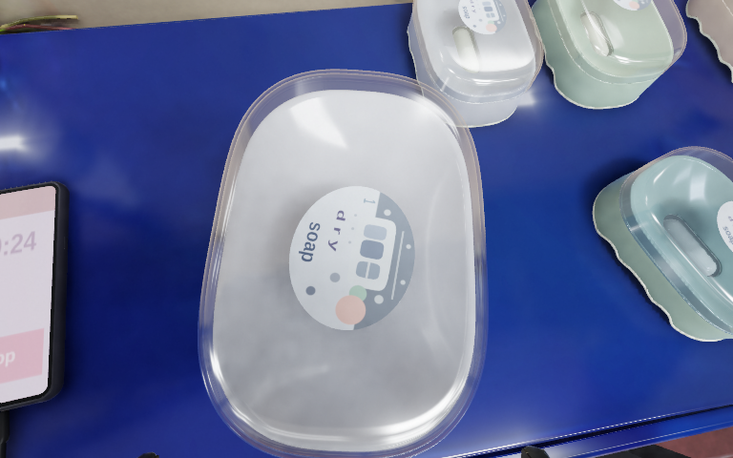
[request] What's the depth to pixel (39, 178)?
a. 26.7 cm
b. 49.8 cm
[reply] a
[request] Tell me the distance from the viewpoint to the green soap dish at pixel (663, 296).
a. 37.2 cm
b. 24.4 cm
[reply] b
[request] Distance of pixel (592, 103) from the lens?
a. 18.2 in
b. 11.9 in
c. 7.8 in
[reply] b
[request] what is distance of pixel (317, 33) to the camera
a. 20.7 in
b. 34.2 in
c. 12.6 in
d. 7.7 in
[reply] c
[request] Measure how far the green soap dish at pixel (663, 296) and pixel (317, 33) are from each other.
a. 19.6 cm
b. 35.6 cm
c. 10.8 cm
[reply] b
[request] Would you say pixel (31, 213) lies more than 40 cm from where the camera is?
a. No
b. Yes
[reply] a
